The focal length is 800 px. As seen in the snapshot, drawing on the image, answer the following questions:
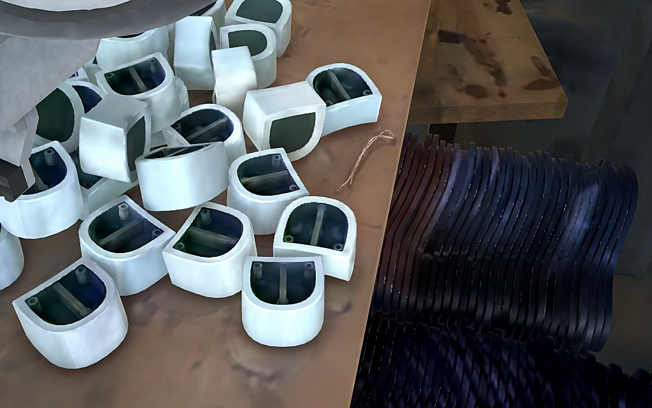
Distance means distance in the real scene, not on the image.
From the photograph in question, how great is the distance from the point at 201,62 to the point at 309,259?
0.612ft

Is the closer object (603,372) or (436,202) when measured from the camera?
(603,372)

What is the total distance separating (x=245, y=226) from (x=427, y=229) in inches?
13.89

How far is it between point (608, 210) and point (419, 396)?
0.893ft

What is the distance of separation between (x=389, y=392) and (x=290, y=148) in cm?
23.9

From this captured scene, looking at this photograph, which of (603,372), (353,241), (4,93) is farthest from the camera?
(603,372)

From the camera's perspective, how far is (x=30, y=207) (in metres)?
0.43

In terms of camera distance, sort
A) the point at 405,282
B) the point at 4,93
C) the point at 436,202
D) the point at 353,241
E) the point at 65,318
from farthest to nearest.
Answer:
the point at 436,202 > the point at 405,282 > the point at 353,241 > the point at 65,318 > the point at 4,93

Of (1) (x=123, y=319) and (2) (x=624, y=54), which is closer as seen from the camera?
(1) (x=123, y=319)

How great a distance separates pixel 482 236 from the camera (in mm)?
770

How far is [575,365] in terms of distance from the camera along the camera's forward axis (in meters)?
0.68

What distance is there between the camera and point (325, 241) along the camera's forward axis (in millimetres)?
466

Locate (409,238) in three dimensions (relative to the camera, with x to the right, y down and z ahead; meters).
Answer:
(0.081, 0.033, 0.770)

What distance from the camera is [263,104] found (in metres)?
0.51

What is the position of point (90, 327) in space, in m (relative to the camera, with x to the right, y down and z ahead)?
(-0.121, 0.063, 0.407)

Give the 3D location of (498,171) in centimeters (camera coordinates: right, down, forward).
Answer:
(17.5, -3.3, 80.4)

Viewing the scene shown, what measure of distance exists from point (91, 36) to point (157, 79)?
36.6 cm

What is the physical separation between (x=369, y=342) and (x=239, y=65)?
0.907 ft

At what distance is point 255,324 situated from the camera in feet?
1.41

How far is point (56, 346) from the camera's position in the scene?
0.41m

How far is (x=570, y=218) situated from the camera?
0.78 meters

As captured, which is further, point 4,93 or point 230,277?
point 230,277

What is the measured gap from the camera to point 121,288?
1.477ft
